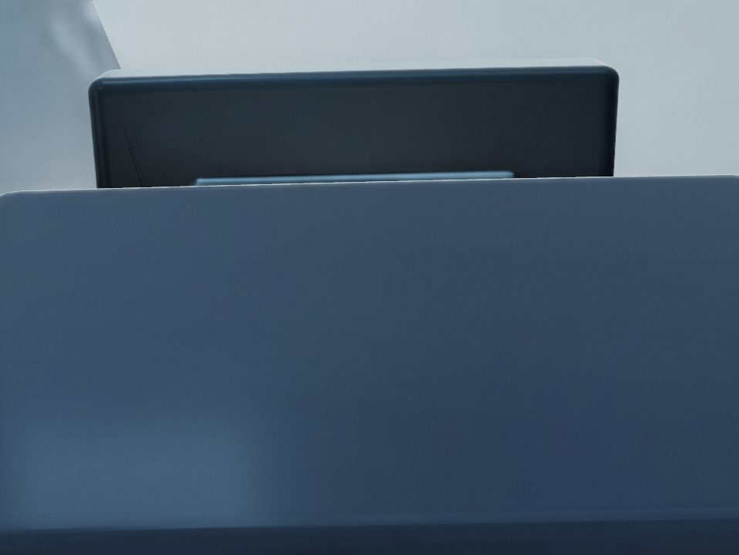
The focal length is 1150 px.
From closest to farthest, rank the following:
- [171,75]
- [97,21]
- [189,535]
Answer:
[189,535], [171,75], [97,21]

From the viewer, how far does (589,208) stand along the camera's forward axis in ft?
0.163

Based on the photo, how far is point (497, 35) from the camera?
16.5 cm

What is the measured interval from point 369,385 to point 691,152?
138mm

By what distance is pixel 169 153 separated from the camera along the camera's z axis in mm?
87

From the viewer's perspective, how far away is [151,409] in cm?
4.1

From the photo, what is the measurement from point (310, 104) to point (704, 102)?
9.9 centimetres

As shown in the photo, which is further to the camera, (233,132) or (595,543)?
(233,132)

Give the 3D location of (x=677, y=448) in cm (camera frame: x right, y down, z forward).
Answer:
(1.1, 0.6, 4.0)

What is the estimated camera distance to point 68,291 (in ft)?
0.151

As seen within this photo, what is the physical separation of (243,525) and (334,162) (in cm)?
5.3

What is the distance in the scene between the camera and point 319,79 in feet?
0.282

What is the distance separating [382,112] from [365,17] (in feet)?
0.264

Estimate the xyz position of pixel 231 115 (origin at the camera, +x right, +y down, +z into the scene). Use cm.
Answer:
(-1.0, -1.2, 8.6)

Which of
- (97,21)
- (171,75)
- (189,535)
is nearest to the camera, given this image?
(189,535)

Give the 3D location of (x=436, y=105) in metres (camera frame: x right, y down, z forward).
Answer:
(0.005, -0.013, 0.086)

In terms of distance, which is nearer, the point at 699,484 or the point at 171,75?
the point at 699,484

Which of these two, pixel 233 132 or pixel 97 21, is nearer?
pixel 233 132

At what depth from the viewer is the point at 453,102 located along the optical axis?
3.40 inches

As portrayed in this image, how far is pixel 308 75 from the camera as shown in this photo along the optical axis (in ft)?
0.283

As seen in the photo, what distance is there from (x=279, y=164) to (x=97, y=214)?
0.038m

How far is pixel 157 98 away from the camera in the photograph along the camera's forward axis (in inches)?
3.38
